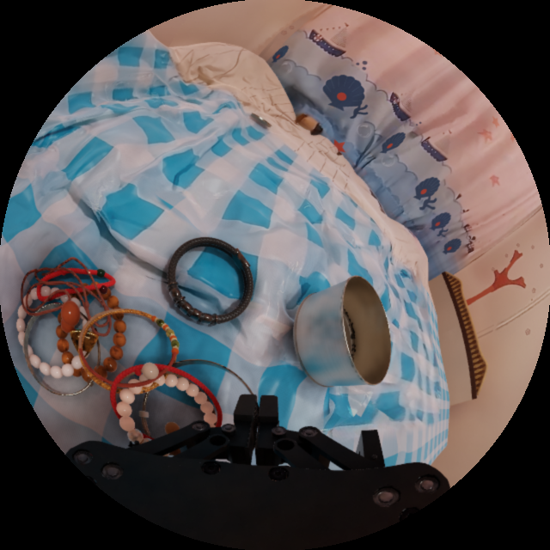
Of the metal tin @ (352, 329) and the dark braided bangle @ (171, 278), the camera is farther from the metal tin.
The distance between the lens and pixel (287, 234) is 9 inches.
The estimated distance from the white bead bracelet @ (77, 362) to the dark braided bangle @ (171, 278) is 4 inches.
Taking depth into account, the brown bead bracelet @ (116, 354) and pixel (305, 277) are 8 inches apart.
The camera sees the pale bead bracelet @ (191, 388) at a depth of 3 inches.
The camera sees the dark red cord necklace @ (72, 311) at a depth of 3 inches.
